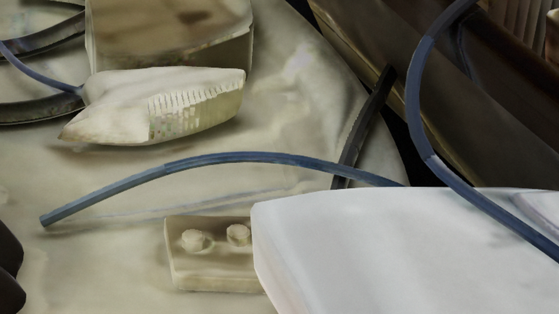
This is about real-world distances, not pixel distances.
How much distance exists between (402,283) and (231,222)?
108 millimetres

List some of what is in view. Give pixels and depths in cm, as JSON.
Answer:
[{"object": "black cable", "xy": [9, 116], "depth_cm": 70.5}, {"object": "blue wire", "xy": [151, 173], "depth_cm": 66.4}, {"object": "off-white wedge-shaped block", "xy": [110, 99], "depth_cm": 69.2}]

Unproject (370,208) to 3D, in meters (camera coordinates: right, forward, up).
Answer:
(0.024, 0.588, -0.014)

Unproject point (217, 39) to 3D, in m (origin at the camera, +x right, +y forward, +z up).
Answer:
(-0.020, 0.716, 0.037)

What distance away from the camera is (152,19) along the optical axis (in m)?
0.72

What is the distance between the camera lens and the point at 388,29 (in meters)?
0.71

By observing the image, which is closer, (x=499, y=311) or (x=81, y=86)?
(x=499, y=311)

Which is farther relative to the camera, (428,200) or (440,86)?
(440,86)

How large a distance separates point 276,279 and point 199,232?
2.78 inches

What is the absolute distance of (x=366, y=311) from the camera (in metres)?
0.56

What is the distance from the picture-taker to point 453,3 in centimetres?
62.0

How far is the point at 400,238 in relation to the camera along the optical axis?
57.9 cm

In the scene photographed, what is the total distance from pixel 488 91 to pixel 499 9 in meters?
0.10

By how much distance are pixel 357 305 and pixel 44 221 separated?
0.14 meters

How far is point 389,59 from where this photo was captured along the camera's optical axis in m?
0.73

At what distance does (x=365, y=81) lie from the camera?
770 mm

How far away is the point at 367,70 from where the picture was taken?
760mm

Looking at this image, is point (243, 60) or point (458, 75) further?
point (243, 60)
